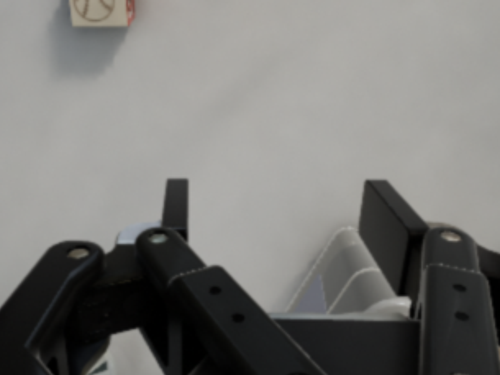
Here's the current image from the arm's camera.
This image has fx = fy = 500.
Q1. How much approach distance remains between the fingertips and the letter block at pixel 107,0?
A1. 12.1 cm

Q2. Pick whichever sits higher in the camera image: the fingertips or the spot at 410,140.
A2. the spot at 410,140

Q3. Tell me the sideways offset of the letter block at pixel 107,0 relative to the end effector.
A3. 7.2 cm left

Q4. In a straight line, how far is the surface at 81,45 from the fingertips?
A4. 18.3 cm

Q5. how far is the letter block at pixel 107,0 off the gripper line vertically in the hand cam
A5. 6.0 cm up

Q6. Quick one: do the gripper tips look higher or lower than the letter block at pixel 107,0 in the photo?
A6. lower

